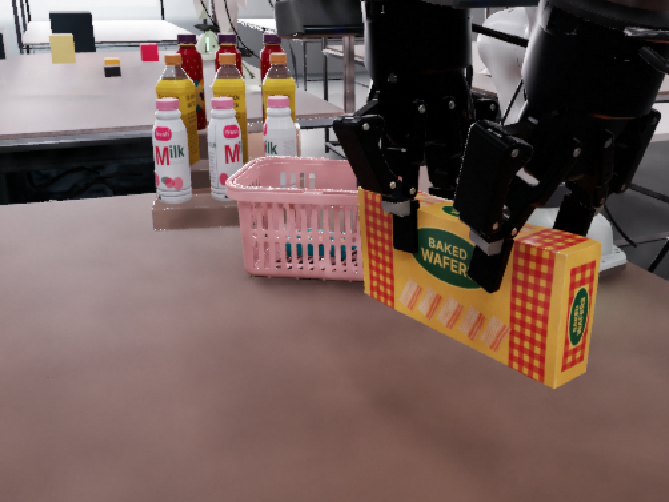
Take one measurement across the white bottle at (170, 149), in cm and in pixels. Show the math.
True span ≈ 19.1 cm
Edge pixels: (166, 98), (175, 203)
Span in pixels = √((175 − 166)² + (203 − 98)²) = 105 px
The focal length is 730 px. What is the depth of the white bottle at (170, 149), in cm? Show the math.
Depth = focal length × true span ÷ span in pixels = 730 × 19.1 ÷ 105 = 132.8 cm
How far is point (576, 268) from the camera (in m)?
0.424
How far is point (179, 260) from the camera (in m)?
1.201
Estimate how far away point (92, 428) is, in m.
0.755
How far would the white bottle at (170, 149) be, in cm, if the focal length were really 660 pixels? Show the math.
Depth = focal length × true span ÷ span in pixels = 660 × 19.1 ÷ 105 = 120.1 cm
